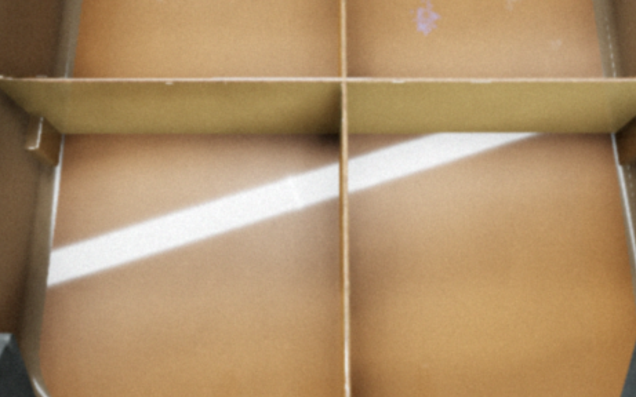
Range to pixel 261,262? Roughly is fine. Close to 10 in.
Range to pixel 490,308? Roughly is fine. Close to 9 in.
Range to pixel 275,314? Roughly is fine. Close to 9 in.
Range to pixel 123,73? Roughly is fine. Close to 11 in.
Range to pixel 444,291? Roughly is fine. Close to 10 in.
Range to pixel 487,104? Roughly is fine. Close to 9 in.
